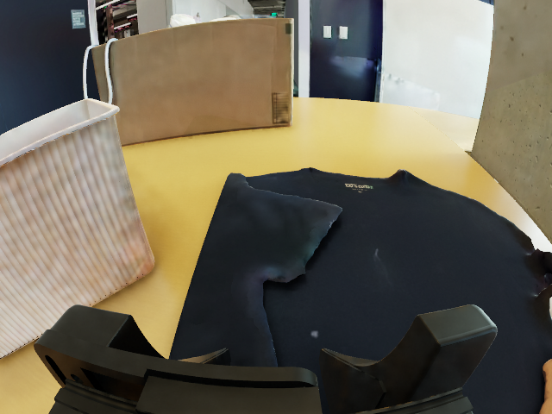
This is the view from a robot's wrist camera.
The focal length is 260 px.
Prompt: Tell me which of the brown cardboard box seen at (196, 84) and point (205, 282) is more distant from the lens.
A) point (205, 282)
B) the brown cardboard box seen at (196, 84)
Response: B

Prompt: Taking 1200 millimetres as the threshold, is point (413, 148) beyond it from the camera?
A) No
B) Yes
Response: A

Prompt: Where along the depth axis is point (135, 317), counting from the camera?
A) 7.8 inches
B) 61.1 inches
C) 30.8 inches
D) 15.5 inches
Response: A

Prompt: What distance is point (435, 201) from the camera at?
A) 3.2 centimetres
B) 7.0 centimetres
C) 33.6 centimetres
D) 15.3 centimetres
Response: C

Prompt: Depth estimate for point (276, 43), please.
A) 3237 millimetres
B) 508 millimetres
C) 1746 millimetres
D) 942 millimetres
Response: B

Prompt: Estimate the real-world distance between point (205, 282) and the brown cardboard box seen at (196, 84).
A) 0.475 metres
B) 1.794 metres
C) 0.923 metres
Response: A

